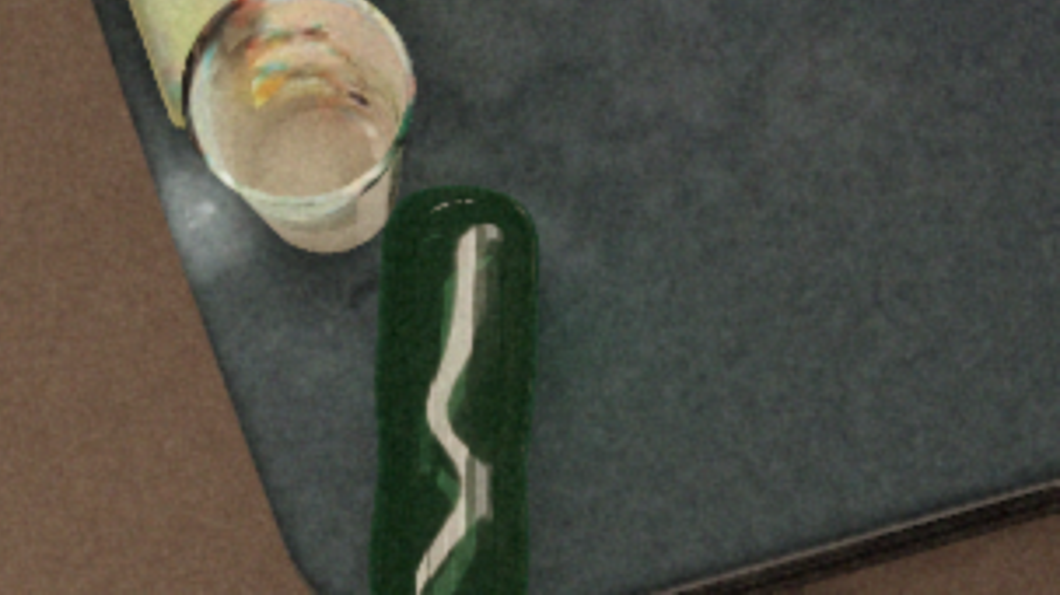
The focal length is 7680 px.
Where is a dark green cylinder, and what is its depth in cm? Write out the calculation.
Position in the image: (439, 488)
Opposite edges: (374, 388), (534, 394)
Size in pixels = sqrt((534 - 374)^2 + (394 - 388)^2) = 160 px
Real size ≈ 5.8 cm
Depth = focal length * real size / size in pixels = 7680 * 5.8 / 160 = 278.4 cm
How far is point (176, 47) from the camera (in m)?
2.831
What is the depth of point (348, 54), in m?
2.810
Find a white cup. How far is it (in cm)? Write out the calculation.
Position in the image: (320, 155)
Opposite edges: (213, 14), (398, 188)
Size in pixels = sqrt((398 - 213)^2 + (188 - 14)^2) = 254 px
Real size ≈ 9.7 cm
Depth = focal length * real size / size in pixels = 7680 * 9.7 / 254 = 293.3 cm
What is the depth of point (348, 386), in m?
2.816
